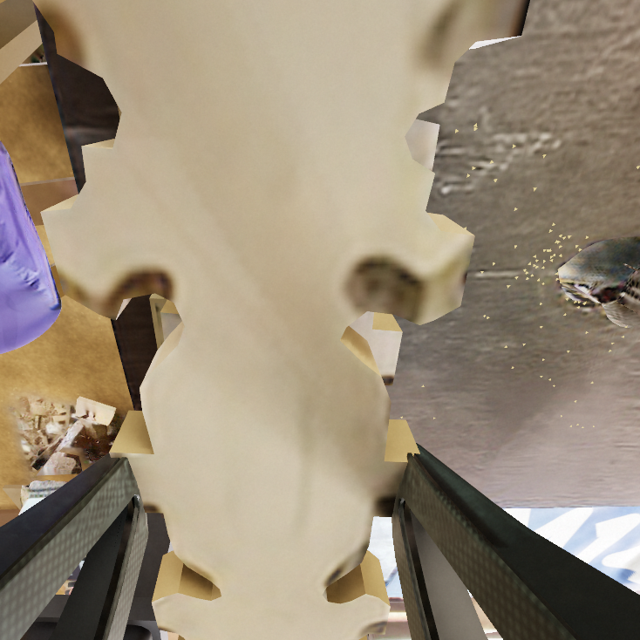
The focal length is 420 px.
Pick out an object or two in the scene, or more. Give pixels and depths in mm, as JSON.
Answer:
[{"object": "notched strip", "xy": [242, 127], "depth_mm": 57}]

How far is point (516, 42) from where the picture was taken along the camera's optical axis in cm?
10.9

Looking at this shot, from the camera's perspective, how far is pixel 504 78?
0.11m

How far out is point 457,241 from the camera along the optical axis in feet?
0.22

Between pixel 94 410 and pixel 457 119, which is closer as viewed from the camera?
pixel 457 119

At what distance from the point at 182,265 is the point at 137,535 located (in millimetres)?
60

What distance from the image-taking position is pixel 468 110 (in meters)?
0.11

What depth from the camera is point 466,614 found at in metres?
0.08

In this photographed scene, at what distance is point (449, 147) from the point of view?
0.12 metres

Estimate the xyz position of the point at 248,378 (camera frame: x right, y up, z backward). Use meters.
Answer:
(-0.013, -0.011, -0.075)

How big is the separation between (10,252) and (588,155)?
0.980 ft

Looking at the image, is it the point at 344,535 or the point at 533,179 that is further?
the point at 533,179

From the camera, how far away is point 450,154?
0.12 metres

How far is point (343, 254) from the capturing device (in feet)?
0.22

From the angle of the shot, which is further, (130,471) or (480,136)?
(480,136)

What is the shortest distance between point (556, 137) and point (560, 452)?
122 mm

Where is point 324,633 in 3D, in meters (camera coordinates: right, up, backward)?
(0.001, -0.090, -0.116)

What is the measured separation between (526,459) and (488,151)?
124 millimetres
